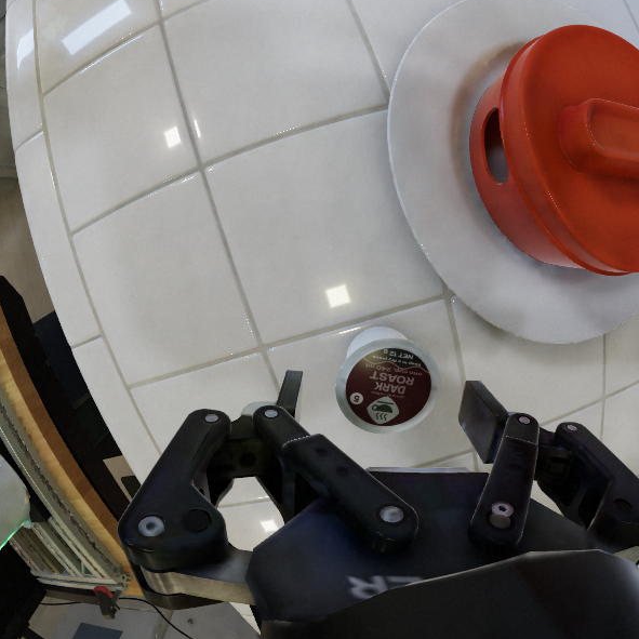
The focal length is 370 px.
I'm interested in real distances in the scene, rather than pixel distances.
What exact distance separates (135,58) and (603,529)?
12.18 inches

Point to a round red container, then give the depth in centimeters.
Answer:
(593, 89), 10.7 centimeters

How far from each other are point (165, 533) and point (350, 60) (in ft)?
0.730

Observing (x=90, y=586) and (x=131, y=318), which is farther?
(x=90, y=586)

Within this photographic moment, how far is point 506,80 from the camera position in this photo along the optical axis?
0.120 meters

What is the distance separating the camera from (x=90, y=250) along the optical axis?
204 millimetres

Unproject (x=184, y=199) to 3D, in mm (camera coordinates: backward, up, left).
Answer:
(-195, 69, 78)

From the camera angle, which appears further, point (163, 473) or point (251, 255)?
point (251, 255)

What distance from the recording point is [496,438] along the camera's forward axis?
0.123 metres

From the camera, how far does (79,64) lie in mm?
171

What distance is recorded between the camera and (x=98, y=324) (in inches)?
8.56

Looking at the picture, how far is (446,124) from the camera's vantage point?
162 millimetres

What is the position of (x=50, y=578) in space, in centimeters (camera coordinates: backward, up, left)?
(-45.7, -50.3, 53.6)

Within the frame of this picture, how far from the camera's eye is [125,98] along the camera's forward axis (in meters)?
0.179

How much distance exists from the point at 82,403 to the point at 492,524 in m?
0.638

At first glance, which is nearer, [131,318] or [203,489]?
[203,489]

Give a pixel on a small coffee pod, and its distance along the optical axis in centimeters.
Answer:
(401,375), 16.5 centimeters

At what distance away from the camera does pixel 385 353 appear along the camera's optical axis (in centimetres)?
16.4

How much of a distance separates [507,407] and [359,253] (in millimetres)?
141
